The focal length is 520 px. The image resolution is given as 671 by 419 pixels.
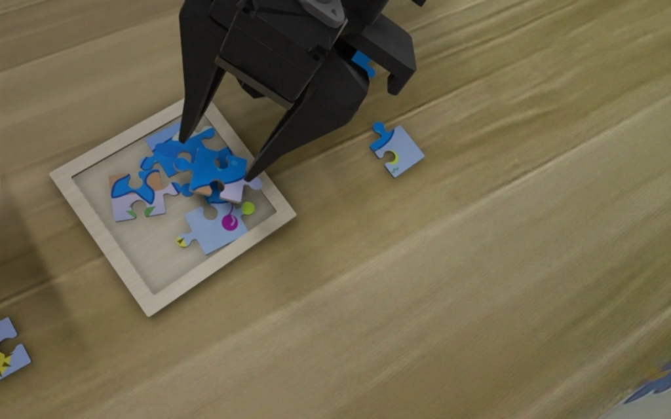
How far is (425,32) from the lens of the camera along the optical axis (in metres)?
0.405

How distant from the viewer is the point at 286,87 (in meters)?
0.145

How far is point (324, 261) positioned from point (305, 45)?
8.70 inches

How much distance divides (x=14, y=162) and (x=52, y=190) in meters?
0.030

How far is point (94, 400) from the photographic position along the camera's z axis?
0.293 metres

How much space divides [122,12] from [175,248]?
0.175m

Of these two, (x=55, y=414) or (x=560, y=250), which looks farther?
(x=560, y=250)

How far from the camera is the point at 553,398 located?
1.127 feet

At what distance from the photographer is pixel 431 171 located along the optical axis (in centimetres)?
37.3

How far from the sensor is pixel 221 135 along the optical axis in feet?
1.131

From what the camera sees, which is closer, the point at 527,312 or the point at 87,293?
the point at 87,293

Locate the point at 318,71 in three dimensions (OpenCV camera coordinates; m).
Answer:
(-0.007, -0.056, 0.211)

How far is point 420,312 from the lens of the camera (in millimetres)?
343

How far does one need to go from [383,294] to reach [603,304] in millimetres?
162

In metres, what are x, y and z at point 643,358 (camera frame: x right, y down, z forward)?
(0.216, 0.105, 0.364)

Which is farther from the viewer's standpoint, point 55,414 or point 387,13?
point 387,13

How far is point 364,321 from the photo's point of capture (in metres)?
0.334
